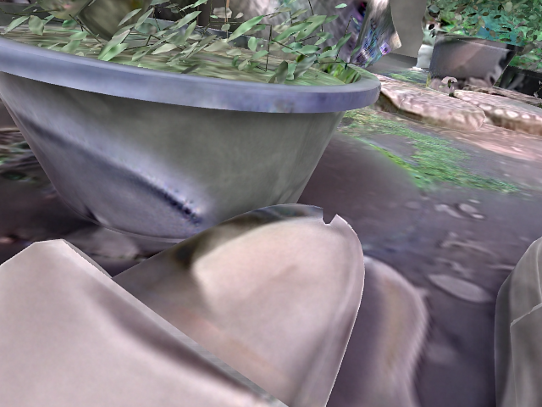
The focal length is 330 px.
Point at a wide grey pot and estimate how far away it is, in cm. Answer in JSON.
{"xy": [160, 100], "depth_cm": 13.7}
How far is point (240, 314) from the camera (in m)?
0.143
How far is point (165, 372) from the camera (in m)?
0.059
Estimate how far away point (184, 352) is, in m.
0.062
